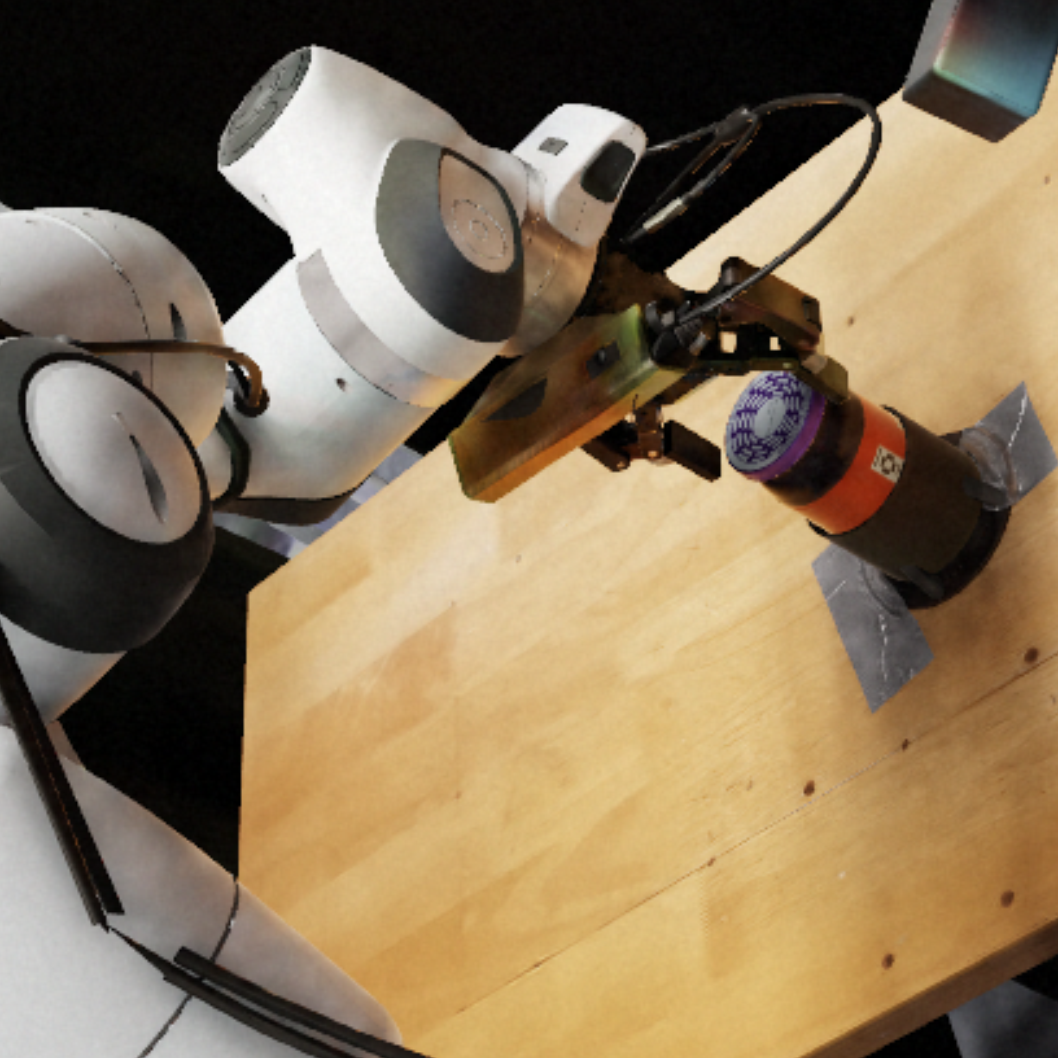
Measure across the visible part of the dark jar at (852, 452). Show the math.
Physical size ≈ 7.1 cm
Edges: (804, 516), (884, 410)
Apparent size = √((884 - 804)² + (516 - 410)²) = 133 px
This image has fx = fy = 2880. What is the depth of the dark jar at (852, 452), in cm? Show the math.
Distance from the camera = focal length · physical size / apparent size = 2880 · 7.1 / 133 = 153.7 cm
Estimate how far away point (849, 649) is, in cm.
159.2
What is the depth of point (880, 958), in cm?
147.4
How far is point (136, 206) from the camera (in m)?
2.119
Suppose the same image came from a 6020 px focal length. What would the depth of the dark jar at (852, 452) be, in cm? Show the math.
Distance from the camera = focal length · physical size / apparent size = 6020 · 7.1 / 133 = 321.4 cm
